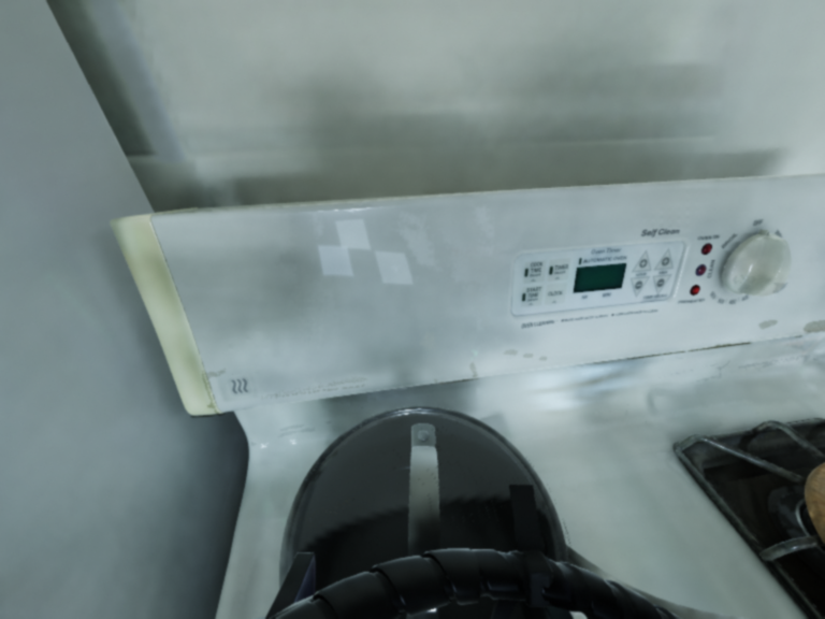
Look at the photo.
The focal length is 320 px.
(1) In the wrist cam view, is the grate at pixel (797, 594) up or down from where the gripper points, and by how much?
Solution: down by 12.6 centimetres
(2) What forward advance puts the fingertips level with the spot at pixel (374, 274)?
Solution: around 8.6 centimetres
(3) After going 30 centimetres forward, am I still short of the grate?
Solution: no
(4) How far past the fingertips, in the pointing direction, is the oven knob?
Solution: around 11.7 centimetres
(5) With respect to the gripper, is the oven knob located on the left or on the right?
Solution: right
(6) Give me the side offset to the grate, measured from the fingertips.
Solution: right by 31.3 centimetres
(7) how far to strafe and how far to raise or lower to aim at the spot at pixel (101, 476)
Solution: left by 19.4 centimetres, then up by 0.3 centimetres
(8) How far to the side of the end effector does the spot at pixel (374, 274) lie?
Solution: left by 2.9 centimetres
